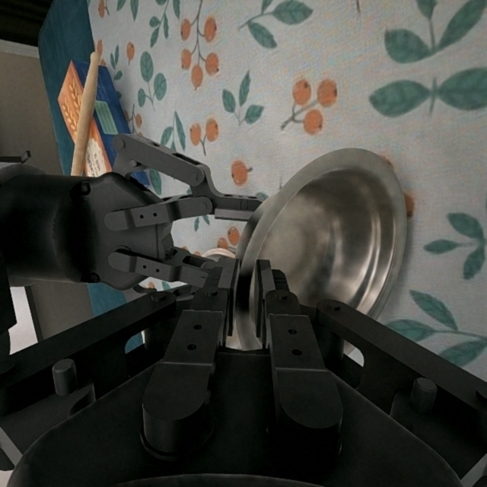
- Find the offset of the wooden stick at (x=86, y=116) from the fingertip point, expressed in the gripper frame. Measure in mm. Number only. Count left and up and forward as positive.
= [+220, +98, +306]
